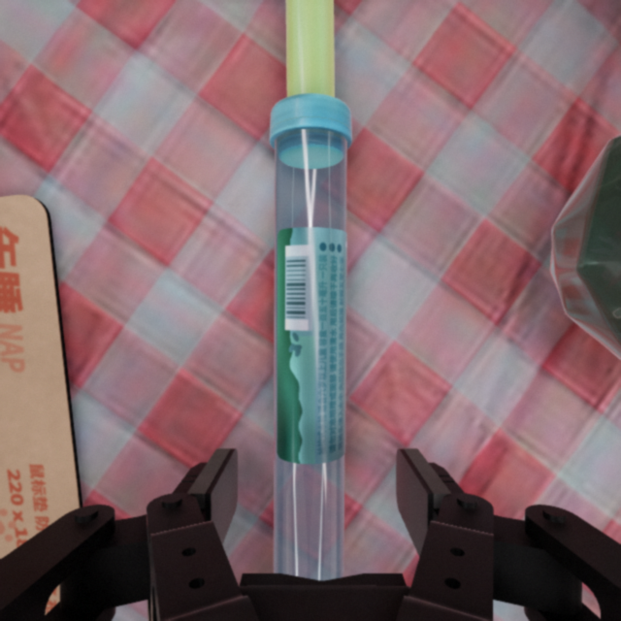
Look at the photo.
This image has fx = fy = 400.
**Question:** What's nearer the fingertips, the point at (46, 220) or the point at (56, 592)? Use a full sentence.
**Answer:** Between the point at (46, 220) and the point at (56, 592), the closer to the fingers is the point at (56, 592).

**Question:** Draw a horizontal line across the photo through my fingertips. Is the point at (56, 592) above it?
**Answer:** No.

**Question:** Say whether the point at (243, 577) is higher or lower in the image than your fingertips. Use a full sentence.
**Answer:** The point at (243, 577) is lower in the image.

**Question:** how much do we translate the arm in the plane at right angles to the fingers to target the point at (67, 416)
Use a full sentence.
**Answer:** Lining up the fingers on the point at (67, 416) means moving them 10.2 centimeters to the left and 1.6 centimeters up.

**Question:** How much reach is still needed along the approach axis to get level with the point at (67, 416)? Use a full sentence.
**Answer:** The approach depth from the fingertips to the point at (67, 416) is about 2.2 centimeters.

